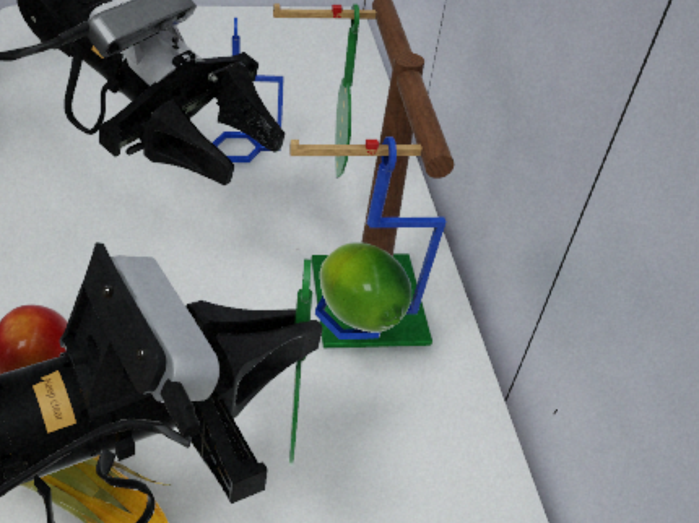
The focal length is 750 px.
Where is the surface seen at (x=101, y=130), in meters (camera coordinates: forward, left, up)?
(0.566, 0.190, 0.100)

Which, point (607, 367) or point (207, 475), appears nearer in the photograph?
point (607, 367)

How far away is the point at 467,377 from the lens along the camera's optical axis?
2.407 feet

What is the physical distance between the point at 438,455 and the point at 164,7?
0.433 meters

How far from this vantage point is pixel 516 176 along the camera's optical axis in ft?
2.319

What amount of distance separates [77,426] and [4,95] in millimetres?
795

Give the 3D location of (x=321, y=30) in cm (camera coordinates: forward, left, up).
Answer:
(123.1, 4.7, 37.6)

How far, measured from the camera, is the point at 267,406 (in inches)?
26.90

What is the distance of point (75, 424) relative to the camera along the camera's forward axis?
364 mm

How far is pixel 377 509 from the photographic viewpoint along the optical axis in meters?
0.622

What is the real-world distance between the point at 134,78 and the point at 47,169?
1.183 feet

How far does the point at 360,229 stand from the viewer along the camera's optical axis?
34.54 inches

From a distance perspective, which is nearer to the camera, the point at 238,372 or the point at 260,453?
the point at 238,372

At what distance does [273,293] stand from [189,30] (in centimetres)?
59.7

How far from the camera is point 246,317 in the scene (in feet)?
1.426

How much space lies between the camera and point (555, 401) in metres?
0.641

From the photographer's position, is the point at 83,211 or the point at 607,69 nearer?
the point at 607,69

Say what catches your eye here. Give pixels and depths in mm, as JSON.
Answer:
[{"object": "green lime", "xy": [366, 276], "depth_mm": 591}, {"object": "blue hanging holder", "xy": [387, 161], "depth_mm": 543}, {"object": "leaf", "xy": [343, 127], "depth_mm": 750}]
